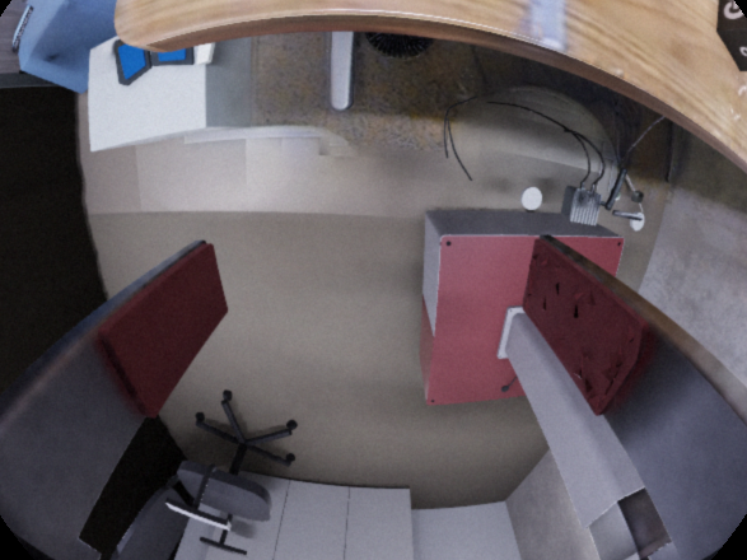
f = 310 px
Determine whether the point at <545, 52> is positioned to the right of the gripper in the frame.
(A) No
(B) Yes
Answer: B
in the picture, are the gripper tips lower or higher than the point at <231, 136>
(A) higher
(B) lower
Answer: B
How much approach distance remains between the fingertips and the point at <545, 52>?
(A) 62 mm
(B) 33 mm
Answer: A
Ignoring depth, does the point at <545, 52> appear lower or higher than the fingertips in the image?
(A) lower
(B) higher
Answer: B
